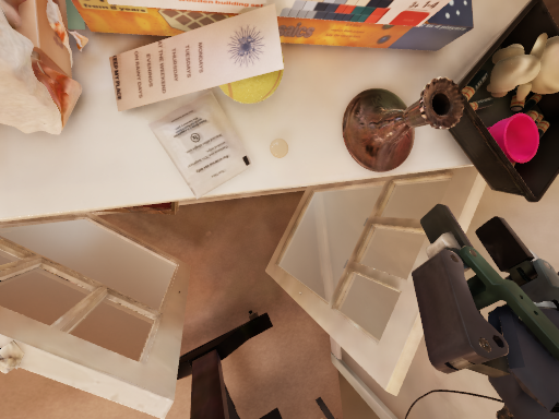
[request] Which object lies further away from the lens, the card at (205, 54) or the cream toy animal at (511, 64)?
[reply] cream toy animal
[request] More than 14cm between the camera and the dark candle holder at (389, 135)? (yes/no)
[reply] yes
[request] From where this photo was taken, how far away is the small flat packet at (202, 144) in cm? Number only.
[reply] 26.2
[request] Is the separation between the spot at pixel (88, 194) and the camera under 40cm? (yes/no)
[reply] yes
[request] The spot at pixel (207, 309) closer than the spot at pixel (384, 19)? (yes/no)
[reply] no
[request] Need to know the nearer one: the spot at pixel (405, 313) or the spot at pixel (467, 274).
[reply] spot at pixel (405, 313)
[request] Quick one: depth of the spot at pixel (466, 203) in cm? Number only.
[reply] 50.2
